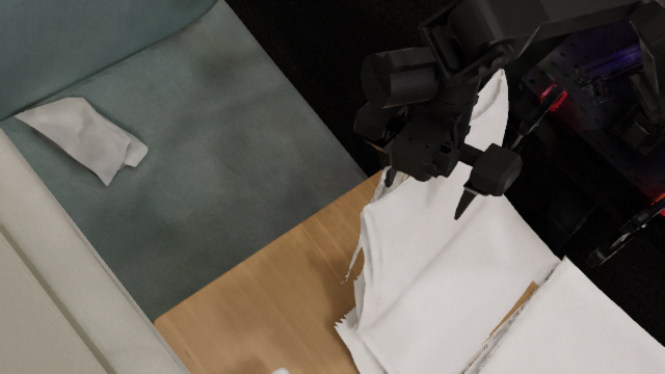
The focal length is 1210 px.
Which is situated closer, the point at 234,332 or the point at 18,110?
the point at 234,332

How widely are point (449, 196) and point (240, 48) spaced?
0.657 metres

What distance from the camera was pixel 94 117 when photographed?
1.901 metres

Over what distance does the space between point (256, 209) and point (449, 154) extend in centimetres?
70.7

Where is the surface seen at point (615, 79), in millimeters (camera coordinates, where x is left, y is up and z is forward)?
(-408, 155, 1746)

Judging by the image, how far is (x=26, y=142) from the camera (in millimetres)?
1883

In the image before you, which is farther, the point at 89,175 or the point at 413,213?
the point at 89,175

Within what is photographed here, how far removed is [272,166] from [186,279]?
0.246 m

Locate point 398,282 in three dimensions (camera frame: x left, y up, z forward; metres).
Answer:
(-0.082, -0.118, 1.508)

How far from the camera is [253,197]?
1930 mm

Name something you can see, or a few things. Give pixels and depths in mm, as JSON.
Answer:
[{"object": "white napkin", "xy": [94, 144], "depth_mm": 1872}]

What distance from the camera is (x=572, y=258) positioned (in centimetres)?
260.7

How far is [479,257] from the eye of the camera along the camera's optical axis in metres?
1.630

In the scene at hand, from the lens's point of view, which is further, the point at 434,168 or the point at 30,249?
the point at 434,168

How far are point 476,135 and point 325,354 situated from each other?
33.4 cm

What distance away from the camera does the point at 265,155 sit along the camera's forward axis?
1970mm

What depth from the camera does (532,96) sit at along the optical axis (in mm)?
1702

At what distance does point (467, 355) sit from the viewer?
158.0 cm
